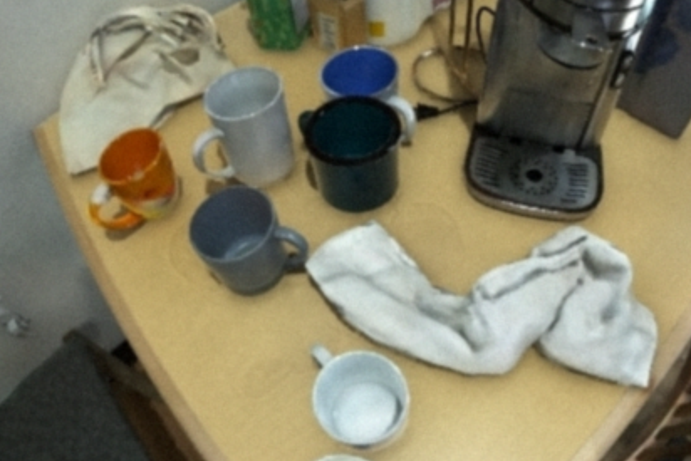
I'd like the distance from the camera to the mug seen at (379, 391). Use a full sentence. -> The mug seen at (379, 391) appears at a camera distance of 459 mm.
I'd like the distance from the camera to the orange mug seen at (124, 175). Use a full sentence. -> The orange mug seen at (124, 175) appears at a camera distance of 553 mm.
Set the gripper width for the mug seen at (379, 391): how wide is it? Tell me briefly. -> Width-wise, the mug seen at (379, 391) comes in at 77 mm.
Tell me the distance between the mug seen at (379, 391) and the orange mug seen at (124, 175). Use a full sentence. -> The real-world distance between the mug seen at (379, 391) and the orange mug seen at (124, 175) is approximately 406 mm.
